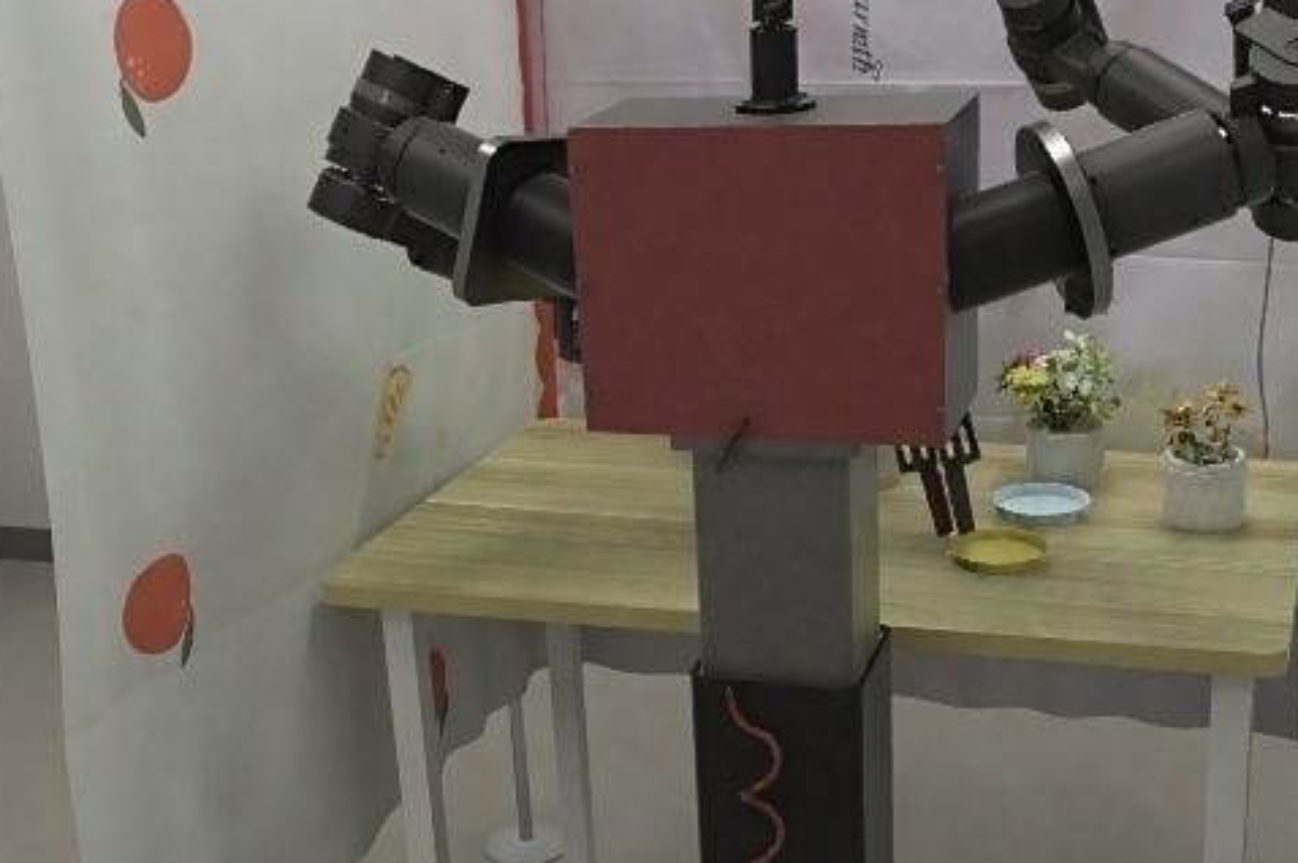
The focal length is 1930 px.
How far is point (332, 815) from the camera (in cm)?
225.5
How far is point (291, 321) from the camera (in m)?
2.044
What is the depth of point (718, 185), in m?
1.573
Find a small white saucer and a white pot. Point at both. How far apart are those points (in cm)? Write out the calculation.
Small white saucer: at (1049, 497), depth ≈ 223.4 cm
White pot: at (1217, 489), depth ≈ 207.9 cm
Difference in the image plane ≈ 14.3 cm
Depth difference = 223.4 - 207.9 = 15.5 cm
Straight-line distance = √(difference in the image plane² + depth difference²) = √(14.3² + 15.5²) = 21.1 cm
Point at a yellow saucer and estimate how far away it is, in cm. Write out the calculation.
Location: (976, 544)
Edge pixels: (947, 550), (1048, 550)
Apparent size = 1048 - 947 = 101 px
Actual size ≈ 10.6 cm
Distance = focal length · actual size / apparent size = 1930 · 10.6 / 101 = 202.6 cm
